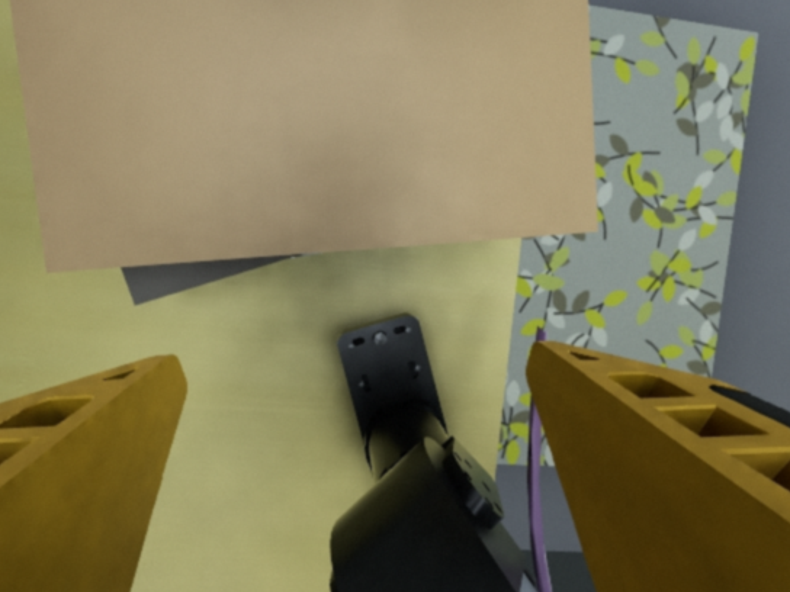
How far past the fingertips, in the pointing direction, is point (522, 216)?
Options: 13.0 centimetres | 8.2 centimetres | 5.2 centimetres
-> 8.2 centimetres
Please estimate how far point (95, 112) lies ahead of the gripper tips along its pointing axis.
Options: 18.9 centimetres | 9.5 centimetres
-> 9.5 centimetres
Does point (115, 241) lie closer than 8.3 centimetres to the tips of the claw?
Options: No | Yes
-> No
